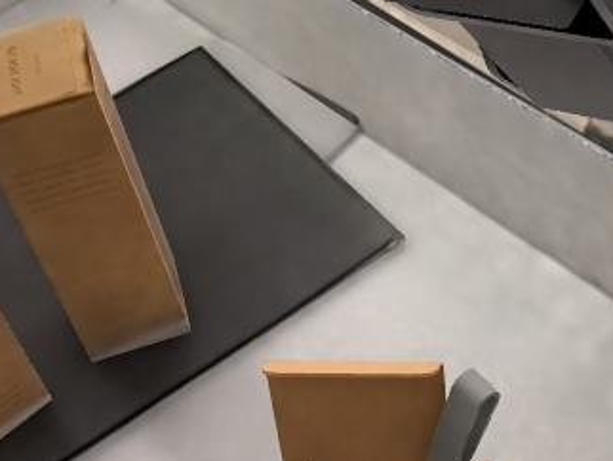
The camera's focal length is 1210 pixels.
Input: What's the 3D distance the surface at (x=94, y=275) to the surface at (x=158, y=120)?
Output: They're about 8.4 inches apart.
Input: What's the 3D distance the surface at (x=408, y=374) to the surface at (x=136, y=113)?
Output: They're about 21.4 inches apart.
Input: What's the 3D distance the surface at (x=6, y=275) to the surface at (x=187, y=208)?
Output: They're about 4.9 inches apart.
